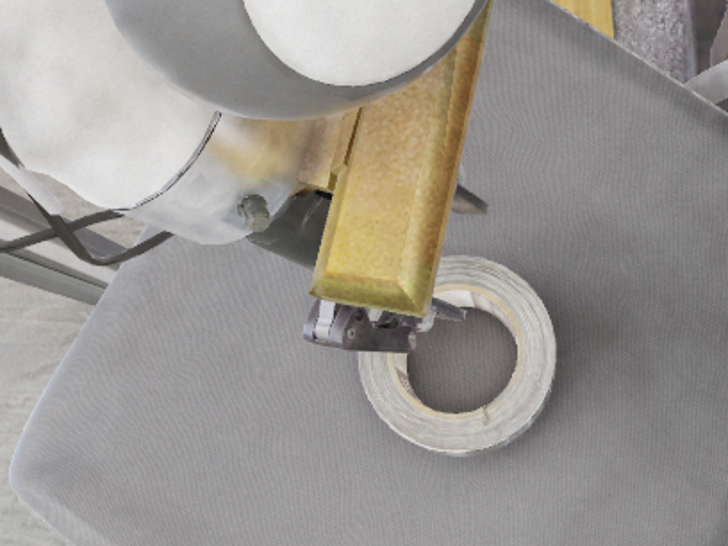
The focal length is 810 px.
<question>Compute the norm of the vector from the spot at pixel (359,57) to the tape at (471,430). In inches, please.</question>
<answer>13 inches</answer>
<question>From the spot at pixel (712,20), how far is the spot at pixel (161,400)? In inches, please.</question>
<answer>45 inches</answer>
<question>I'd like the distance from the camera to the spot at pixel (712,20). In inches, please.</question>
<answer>52 inches</answer>
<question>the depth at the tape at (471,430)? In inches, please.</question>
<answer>19 inches</answer>
